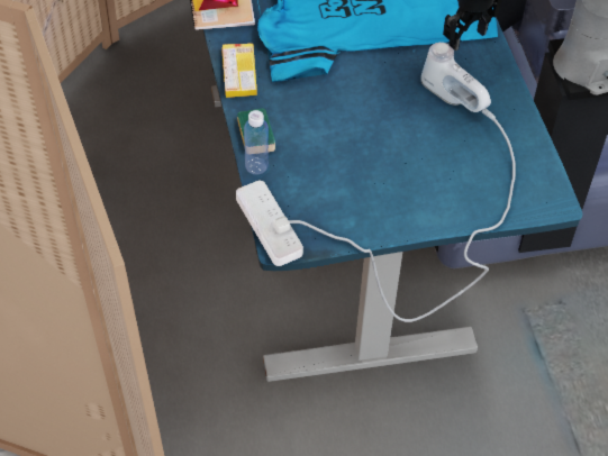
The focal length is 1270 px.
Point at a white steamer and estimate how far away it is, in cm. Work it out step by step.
Pixel: (437, 66)
Opposite edges: (428, 55), (475, 112)
Size in pixels = sqrt((475 - 428)**2 + (112 - 55)**2) = 74 px
True size ~ 17.0 cm
Depth = focal length * true size / size in pixels = 1270 * 17.0 / 74 = 291.8 cm
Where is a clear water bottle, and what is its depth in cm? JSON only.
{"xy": [253, 165], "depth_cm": 280.4}
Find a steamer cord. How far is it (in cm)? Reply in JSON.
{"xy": [488, 115], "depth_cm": 284.3}
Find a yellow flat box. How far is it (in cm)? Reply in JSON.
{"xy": [235, 69], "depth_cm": 300.0}
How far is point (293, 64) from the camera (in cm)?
300.2
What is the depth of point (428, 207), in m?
2.75
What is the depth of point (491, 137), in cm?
285.9
